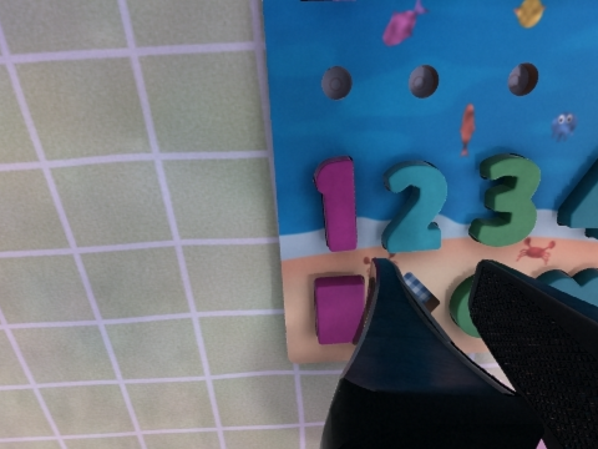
Could you check if the point at 410,172 is closer to the camera than 2 inches?
No

How far would I have to move to get from the point at 527,49 to the point at 462,150 in a straight line? In inches, please.
Approximately 1.6 inches

Give me the depth of the point at 462,150. In inches, please.
Approximately 4.8 inches

